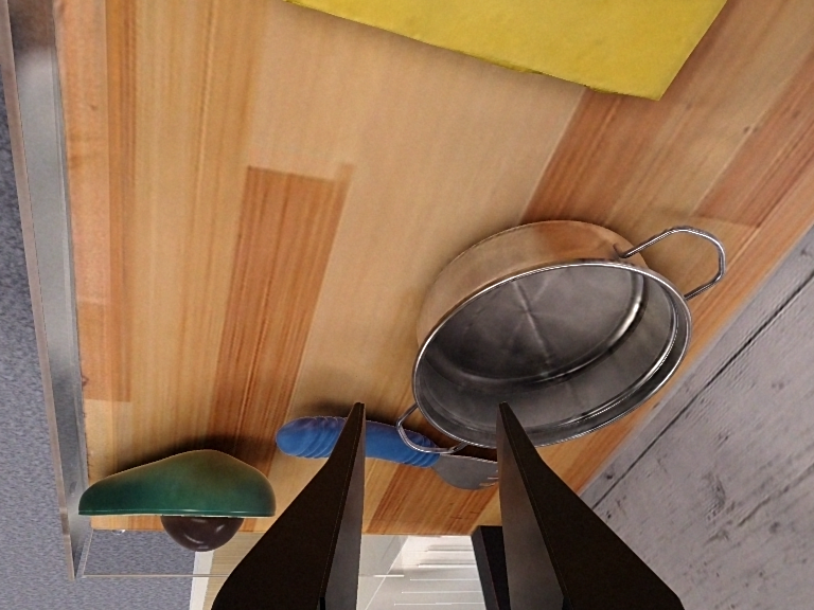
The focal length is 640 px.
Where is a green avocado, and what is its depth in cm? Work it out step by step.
Position in the image: (193, 502)
Opposite edges: (168, 535), (195, 450)
Size in pixels = √((195 − 168)² + (535 − 450)²) = 89 px
Physical size ≈ 3.5 cm
Depth = focal length × physical size ÷ size in pixels = 640 × 3.5 ÷ 89 = 25.2 cm
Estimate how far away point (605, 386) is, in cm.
26.1
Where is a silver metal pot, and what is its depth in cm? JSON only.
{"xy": [567, 334], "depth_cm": 25.9}
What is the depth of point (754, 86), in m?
0.193
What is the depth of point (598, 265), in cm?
19.3
